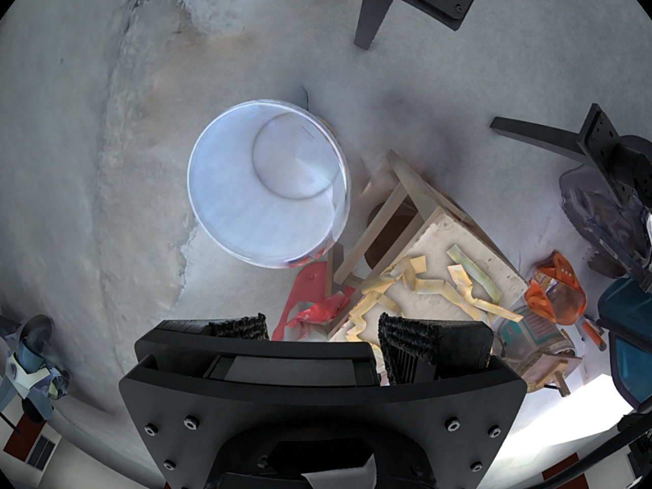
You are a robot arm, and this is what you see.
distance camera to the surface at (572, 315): 73.7 centimeters.
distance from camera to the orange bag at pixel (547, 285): 91.6 centimeters.
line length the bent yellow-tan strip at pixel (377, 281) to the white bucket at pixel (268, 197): 49.0 centimeters.
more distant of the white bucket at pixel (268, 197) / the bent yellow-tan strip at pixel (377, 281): The white bucket.
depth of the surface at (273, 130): 71.8 centimeters.
